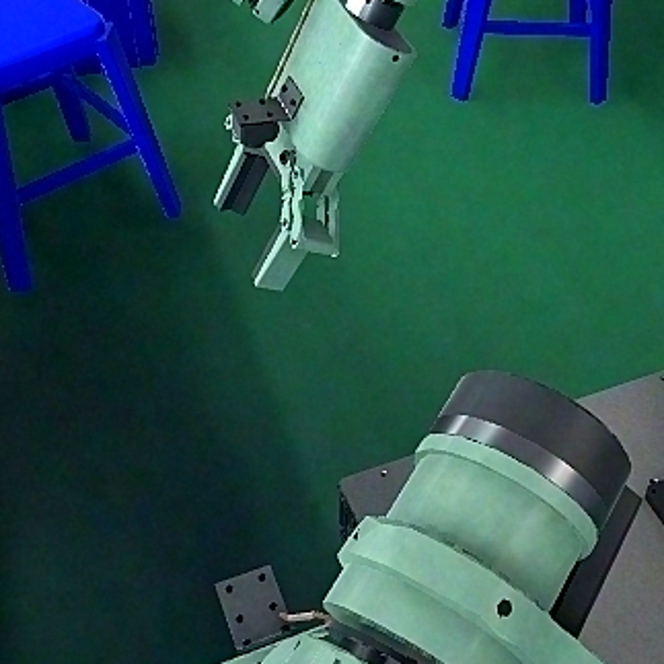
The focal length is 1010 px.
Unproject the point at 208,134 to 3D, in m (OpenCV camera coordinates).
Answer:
(-0.294, -0.480, 2.520)

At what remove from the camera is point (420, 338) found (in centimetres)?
203.3

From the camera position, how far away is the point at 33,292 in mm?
2141

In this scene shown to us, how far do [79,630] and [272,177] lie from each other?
1.166 meters

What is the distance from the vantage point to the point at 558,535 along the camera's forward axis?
256mm

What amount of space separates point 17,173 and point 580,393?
4.525 ft

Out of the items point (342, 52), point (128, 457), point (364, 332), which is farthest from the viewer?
point (364, 332)

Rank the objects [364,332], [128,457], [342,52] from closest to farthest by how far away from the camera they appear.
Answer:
[342,52] → [128,457] → [364,332]

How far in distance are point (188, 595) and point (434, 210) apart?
1.072m

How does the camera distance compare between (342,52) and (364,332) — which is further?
(364,332)

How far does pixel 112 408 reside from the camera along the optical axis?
1.924 meters

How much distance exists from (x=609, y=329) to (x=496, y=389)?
1.849 m

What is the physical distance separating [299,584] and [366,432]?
333 millimetres

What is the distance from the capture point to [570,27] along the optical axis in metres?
2.490

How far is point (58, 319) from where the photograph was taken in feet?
6.844

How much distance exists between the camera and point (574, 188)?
2368 mm

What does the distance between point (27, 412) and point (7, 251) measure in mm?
352

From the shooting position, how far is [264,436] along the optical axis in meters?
1.868

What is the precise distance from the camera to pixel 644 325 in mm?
2046

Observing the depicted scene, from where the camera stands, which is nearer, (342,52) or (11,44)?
(342,52)

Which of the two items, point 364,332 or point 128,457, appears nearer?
point 128,457

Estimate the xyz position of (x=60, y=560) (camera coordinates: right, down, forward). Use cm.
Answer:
(-43.6, 37.2, 170.2)

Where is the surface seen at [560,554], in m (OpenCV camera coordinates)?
(0.060, 0.058, 0.257)
